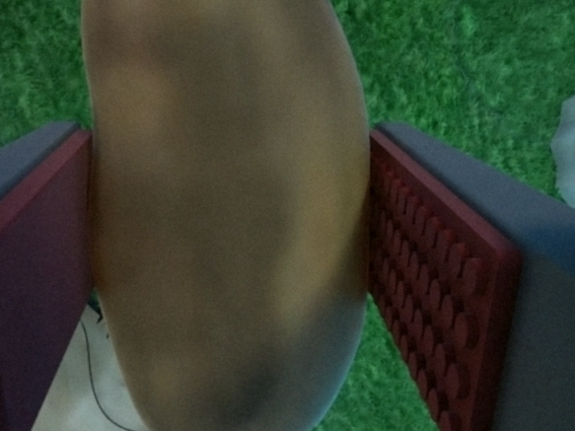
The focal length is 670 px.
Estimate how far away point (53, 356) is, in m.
0.08
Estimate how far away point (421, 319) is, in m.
0.07
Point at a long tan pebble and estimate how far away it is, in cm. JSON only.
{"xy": [232, 261], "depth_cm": 8.6}
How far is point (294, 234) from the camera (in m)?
0.09
